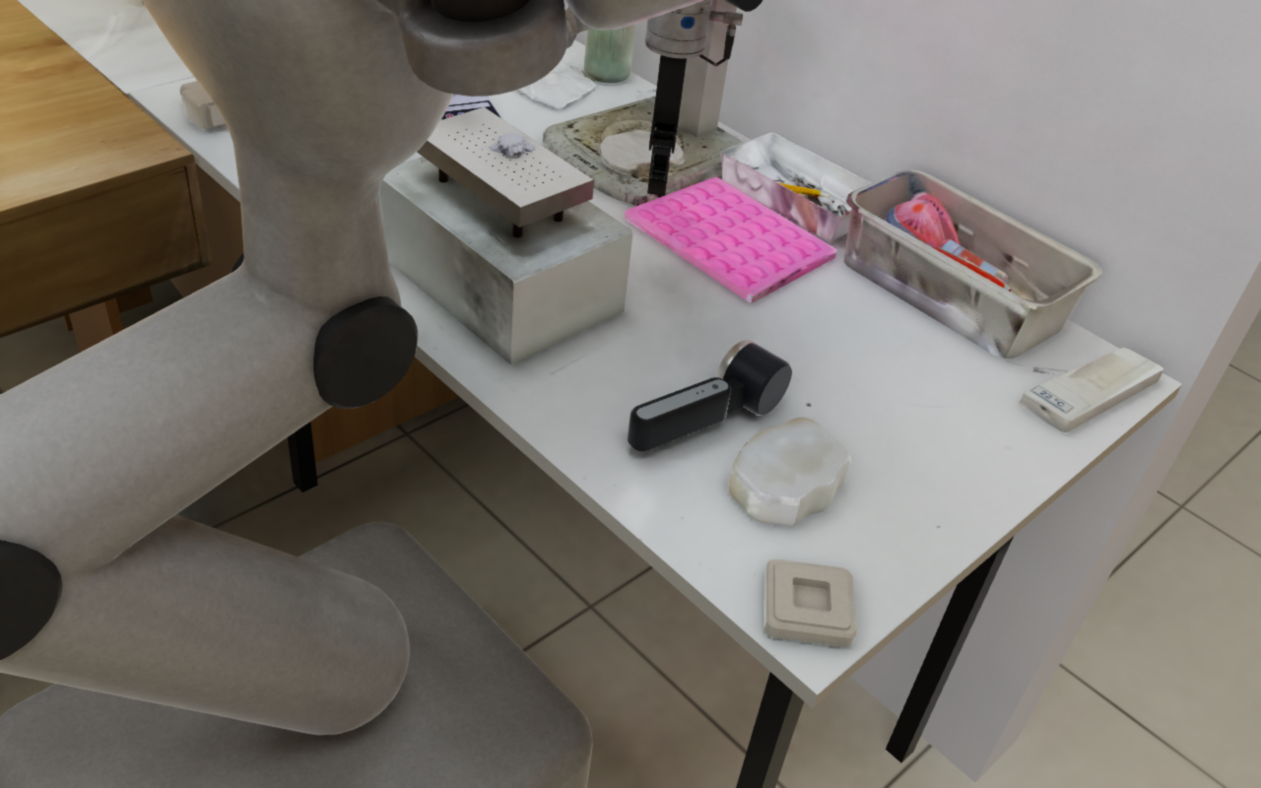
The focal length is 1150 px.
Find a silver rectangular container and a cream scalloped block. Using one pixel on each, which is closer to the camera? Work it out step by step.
Silver rectangular container: pixel (1032, 260), depth ≈ 124.7 cm
Cream scalloped block: pixel (795, 470), depth ≈ 98.0 cm
Depths: 98.0 < 124.7
Answer: cream scalloped block
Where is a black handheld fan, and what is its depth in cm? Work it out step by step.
Pixel: (671, 416)
Edge pixels: (636, 450), (782, 359)
Size in the image = √((782 - 636)² + (450 - 359)²) = 172 px
Physical size ≈ 16.3 cm
Depth = focal length · physical size / size in the image = 1150 · 16.3 / 172 = 109.0 cm
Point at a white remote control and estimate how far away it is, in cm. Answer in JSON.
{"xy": [1116, 370], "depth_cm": 116.3}
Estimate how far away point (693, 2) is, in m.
0.69
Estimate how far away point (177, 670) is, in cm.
101.3
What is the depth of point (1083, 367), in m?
1.16
